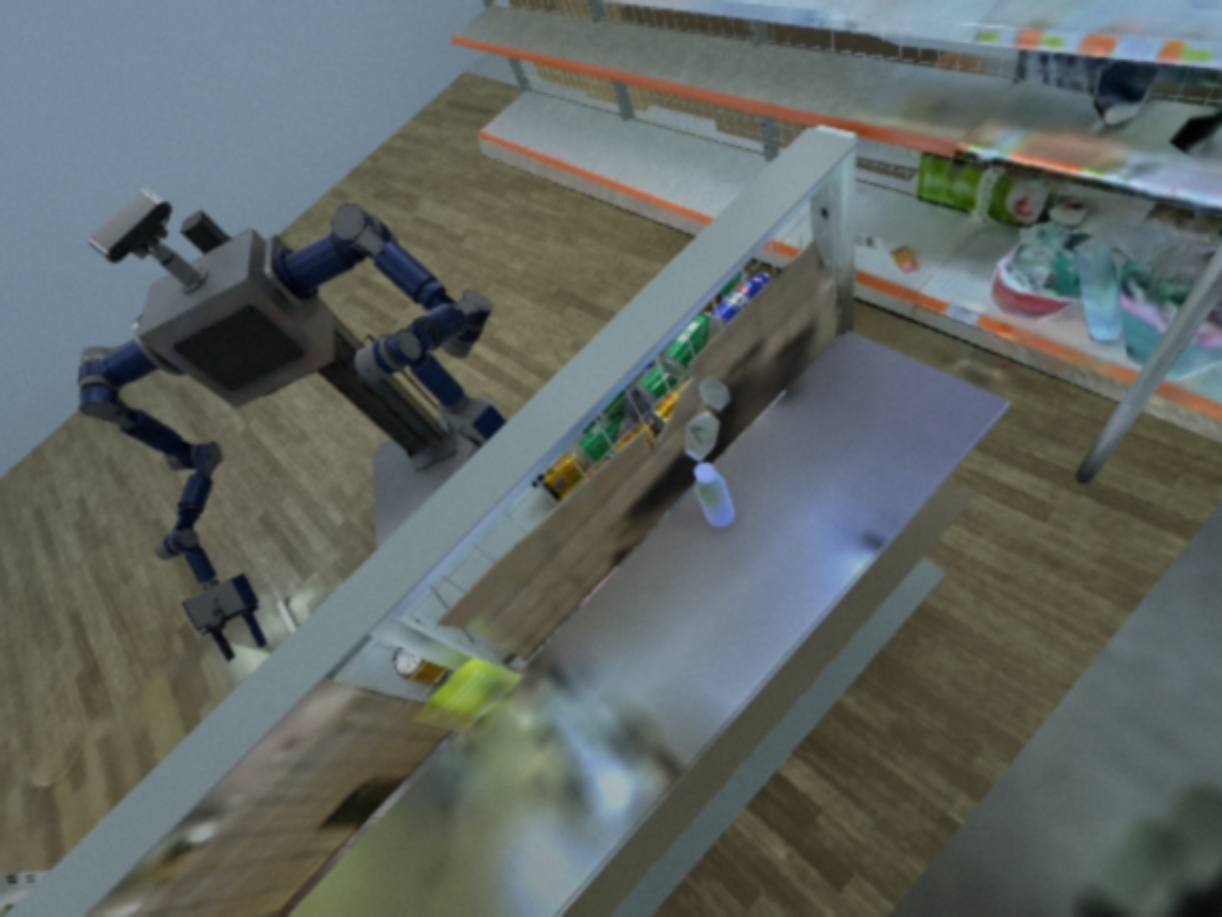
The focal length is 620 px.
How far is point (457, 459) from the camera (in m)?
2.146
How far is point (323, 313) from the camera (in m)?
1.487
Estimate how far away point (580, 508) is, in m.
0.944
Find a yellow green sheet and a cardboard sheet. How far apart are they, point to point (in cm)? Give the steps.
Yellow green sheet: pixel (469, 690), depth ≈ 93.7 cm
Cardboard sheet: pixel (584, 531), depth ≈ 98.7 cm
Offset in the image plane ≈ 29.3 cm
Depth offset = 98.7 - 93.7 = 5.0 cm
Total distance = sqrt(offset in the image plane^2 + depth offset^2) = sqrt(29.3^2 + 5.0^2) = 29.7 cm
